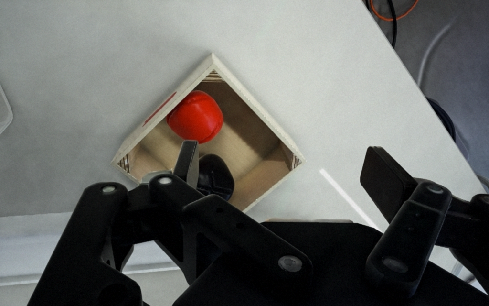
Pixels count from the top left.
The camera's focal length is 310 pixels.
How far must the fingertips go to be at pixel 389,67?
Answer:
236mm.
what in-plane offset gets the end effector aligned with pixel 191,69 in the wrist cam view
Answer:
Left: 64mm / up: 9mm.
TCP to pixel 420,167, side/vertical/depth components?
Answer:
Right: 220mm / down: 122mm / forward: 184mm.
Along the tool's pointing axis, how far past the tip is pixel 191,69?
Answer:
168mm.
